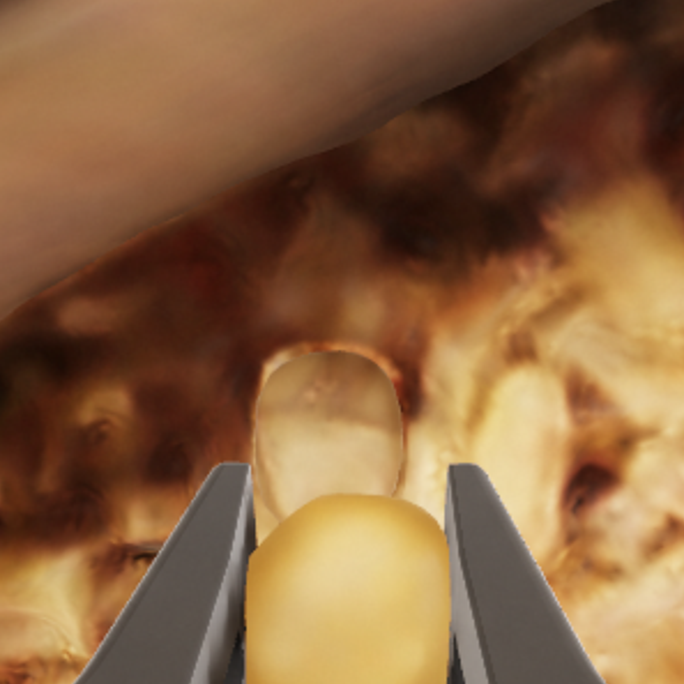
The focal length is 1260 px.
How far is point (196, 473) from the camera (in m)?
0.222
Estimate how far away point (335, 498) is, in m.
0.116
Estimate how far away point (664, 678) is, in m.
0.201
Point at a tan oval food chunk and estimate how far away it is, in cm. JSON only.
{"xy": [335, 436], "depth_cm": 19.5}
